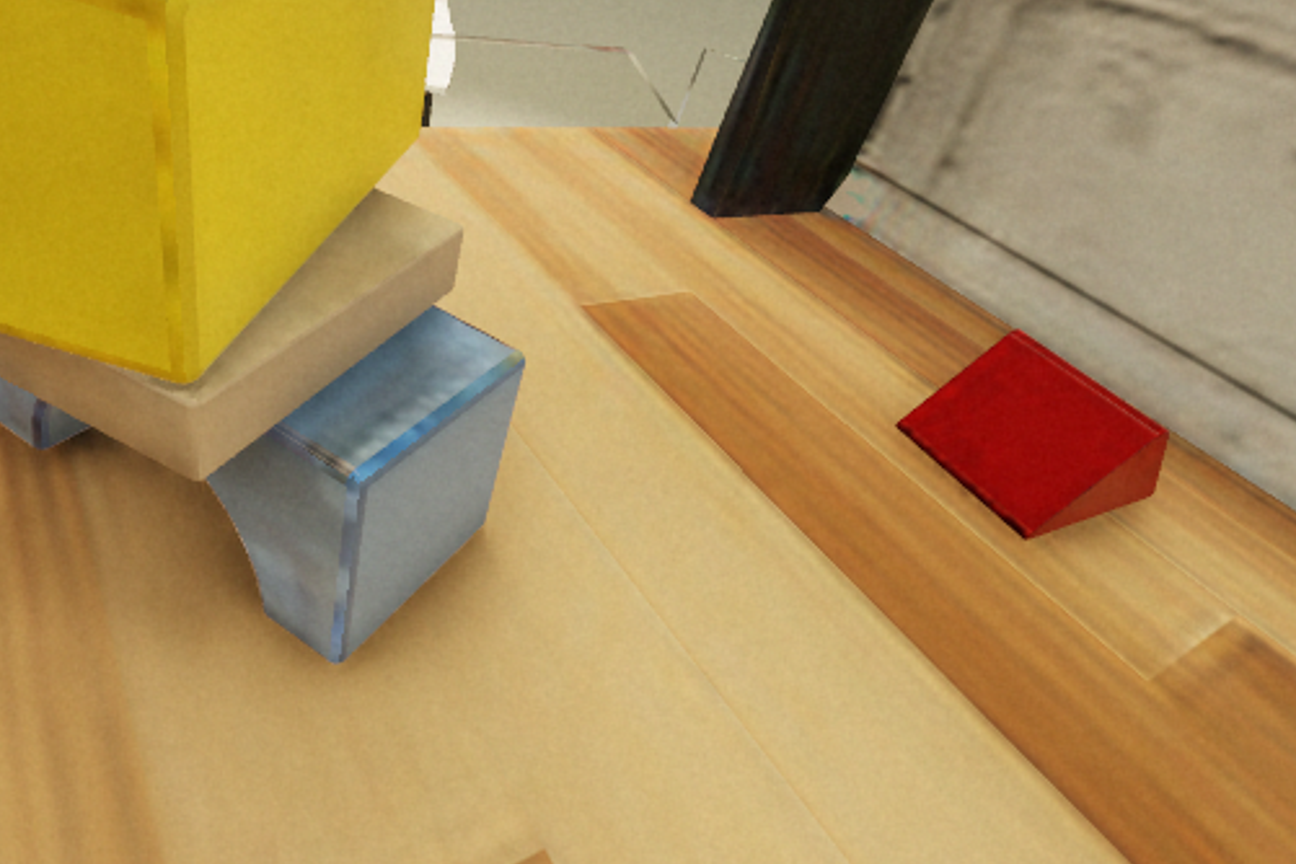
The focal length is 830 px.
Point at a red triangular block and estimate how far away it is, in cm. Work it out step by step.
Location: (1048, 425)
Opposite edges: (964, 370), (1120, 506)
Span in the image = sqrt((1120 - 964)^2 + (506 - 370)^2) = 207 px
True span ≈ 3.5 cm
Depth = focal length * true span / span in the image = 830 * 3.5 / 207 = 14.0 cm
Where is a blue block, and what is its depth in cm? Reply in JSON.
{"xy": [397, 492], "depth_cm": 8.1}
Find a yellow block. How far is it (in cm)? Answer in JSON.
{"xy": [24, 133], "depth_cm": 5.3}
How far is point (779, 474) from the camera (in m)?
0.135
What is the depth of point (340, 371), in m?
0.082
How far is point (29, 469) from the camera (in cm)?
10.3
